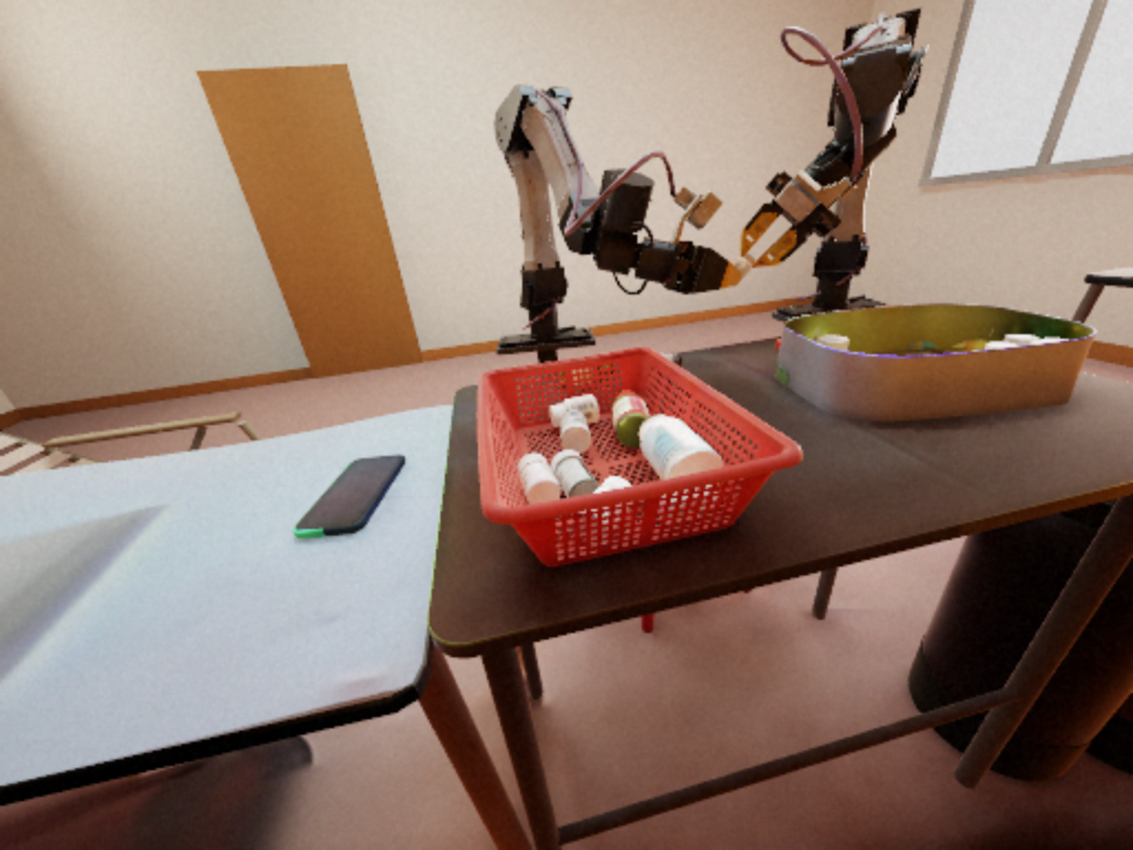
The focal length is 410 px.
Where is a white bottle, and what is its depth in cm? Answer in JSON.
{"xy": [532, 468], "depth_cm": 37.9}
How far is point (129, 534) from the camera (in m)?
0.453
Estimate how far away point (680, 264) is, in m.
0.557
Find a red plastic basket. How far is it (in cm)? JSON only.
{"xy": [773, 450], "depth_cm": 30.6}
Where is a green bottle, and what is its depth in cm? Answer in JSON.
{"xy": [629, 428], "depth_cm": 44.2}
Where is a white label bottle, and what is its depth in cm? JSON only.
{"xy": [576, 432], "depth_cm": 44.3}
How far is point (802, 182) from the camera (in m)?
0.465
